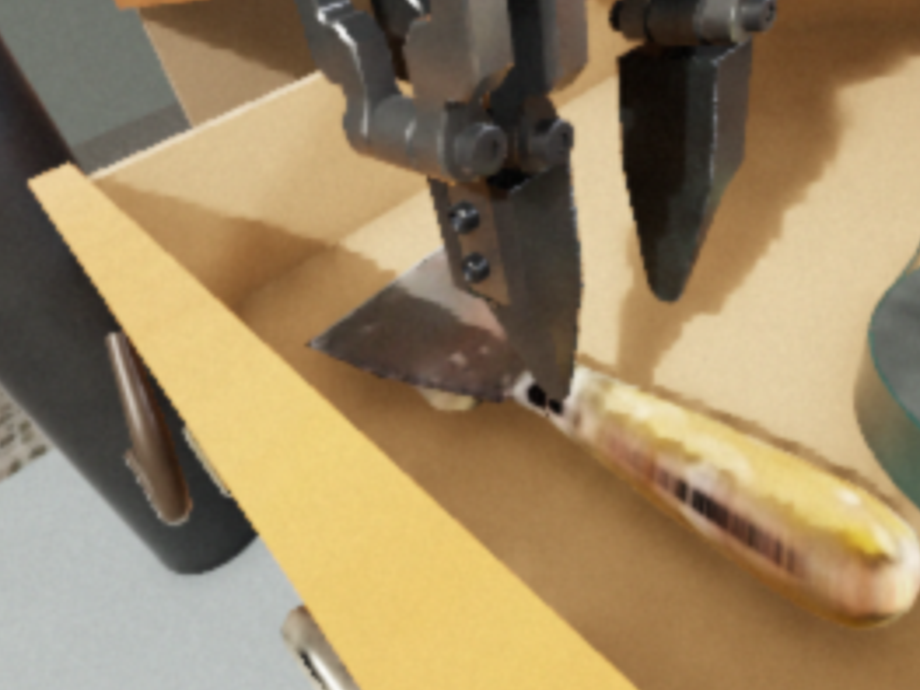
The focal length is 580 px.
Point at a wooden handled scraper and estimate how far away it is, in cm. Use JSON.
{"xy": [771, 495], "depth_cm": 11.8}
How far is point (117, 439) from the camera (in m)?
0.440
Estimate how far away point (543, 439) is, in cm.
16.8
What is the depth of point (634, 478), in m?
0.137
